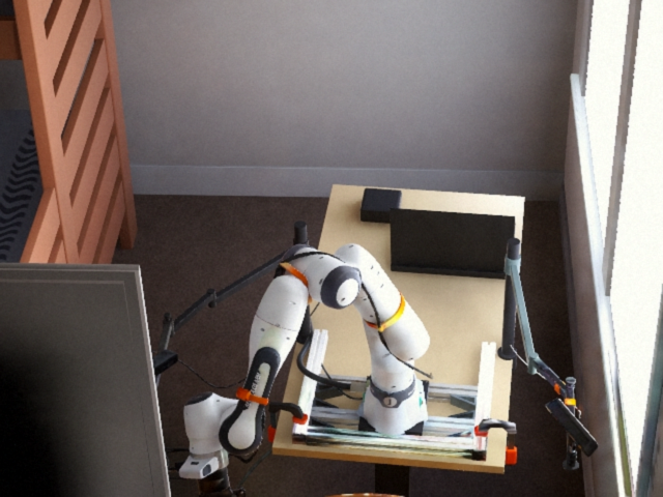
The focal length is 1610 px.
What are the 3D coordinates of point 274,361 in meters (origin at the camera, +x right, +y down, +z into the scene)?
(-0.133, 0.262, 3.720)

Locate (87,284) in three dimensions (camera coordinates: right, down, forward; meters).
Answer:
(-0.416, 0.061, 2.748)

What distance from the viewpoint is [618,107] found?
14.258ft

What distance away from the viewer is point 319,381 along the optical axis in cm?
437.6

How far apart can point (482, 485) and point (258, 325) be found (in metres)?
1.636

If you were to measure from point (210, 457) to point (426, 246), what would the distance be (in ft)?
3.939

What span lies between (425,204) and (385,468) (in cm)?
102.7

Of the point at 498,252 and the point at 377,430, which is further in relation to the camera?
the point at 498,252

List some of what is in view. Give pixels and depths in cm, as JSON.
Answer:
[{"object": "small black box", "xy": [371, 204], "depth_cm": 500.5}, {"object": "laptop", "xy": [435, 245], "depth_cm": 473.2}]

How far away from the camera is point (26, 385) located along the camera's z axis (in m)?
2.902

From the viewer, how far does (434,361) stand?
4.515 metres

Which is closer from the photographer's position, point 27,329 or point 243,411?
point 27,329

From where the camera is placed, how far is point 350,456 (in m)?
4.249

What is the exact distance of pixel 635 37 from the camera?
4.089 meters

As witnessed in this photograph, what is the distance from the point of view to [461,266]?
478.6 centimetres

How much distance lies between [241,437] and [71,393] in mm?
860

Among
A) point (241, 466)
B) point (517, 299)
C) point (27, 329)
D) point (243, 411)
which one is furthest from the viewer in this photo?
point (241, 466)

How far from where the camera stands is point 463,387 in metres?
4.377
